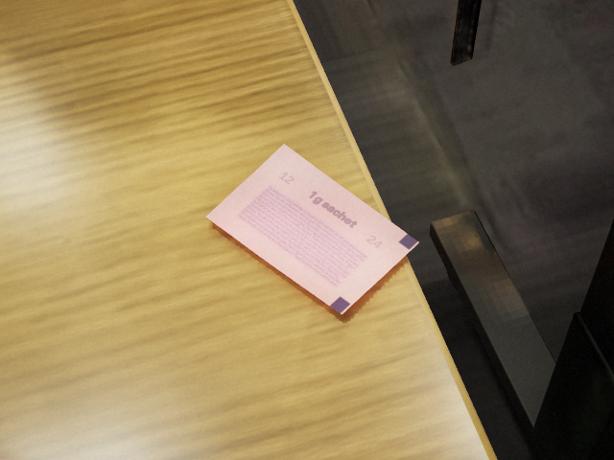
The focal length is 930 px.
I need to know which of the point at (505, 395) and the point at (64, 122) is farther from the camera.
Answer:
The point at (505, 395)
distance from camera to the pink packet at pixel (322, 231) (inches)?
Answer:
~10.6 inches
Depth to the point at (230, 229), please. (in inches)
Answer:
~10.7 inches
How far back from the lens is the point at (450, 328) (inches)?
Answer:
~45.3 inches
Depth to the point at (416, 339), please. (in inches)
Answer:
~9.9 inches
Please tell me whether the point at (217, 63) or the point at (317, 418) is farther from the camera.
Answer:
The point at (217, 63)
